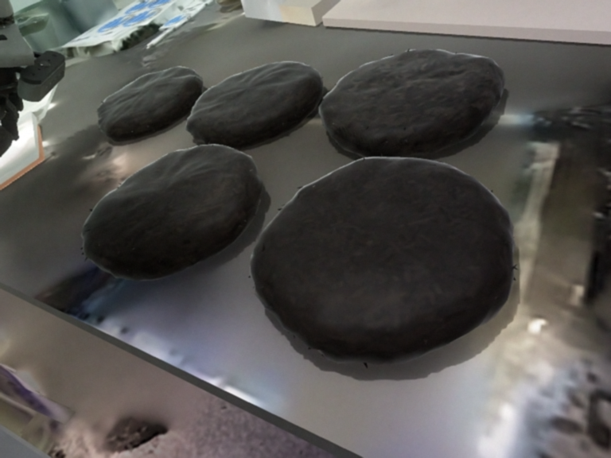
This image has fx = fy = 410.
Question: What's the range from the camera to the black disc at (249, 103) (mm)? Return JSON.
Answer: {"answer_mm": 563}

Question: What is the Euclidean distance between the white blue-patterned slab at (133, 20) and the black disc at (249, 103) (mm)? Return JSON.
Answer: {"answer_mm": 964}

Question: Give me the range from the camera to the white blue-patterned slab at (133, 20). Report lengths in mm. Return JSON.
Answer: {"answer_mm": 1265}

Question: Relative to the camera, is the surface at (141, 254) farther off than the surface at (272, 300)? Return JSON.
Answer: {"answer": true}

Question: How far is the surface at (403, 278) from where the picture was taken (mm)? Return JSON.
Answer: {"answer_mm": 277}

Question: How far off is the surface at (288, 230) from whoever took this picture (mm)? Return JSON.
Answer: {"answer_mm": 346}

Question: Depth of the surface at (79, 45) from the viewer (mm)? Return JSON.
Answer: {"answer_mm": 1227}

